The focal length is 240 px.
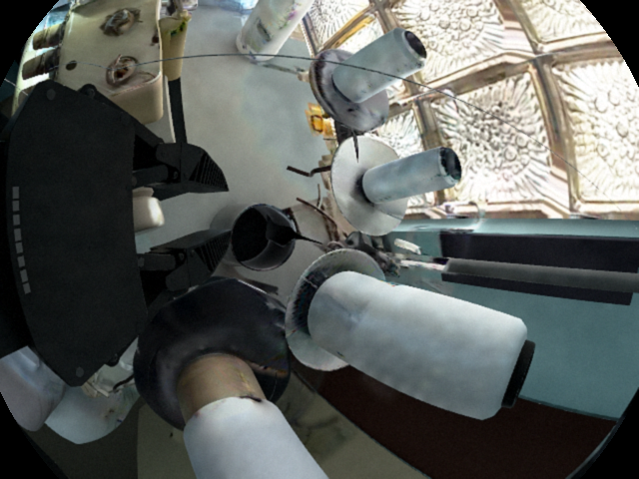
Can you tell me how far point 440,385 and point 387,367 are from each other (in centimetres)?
3.5

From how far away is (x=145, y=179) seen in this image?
0.274 ft

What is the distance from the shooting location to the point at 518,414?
0.201 meters

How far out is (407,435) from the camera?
308 mm

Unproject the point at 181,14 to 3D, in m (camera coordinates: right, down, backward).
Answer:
(-0.108, -0.175, -0.109)

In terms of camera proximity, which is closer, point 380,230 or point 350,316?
point 350,316

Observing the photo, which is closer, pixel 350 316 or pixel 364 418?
pixel 350 316

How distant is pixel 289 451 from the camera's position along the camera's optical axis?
0.284 feet

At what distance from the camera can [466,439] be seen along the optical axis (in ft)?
0.771

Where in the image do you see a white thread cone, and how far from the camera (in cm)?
[386,182], 22.7 cm

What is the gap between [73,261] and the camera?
0.041 metres

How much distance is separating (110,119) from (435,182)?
0.693 feet

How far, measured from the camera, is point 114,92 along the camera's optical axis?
0.098 metres

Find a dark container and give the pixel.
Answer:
(262, 235)

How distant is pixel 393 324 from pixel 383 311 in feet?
0.041

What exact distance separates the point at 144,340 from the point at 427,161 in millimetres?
271

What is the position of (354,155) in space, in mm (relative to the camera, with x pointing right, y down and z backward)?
(40, -95, -262)

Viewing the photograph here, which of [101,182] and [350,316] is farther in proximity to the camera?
[350,316]

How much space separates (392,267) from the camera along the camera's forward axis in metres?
0.269
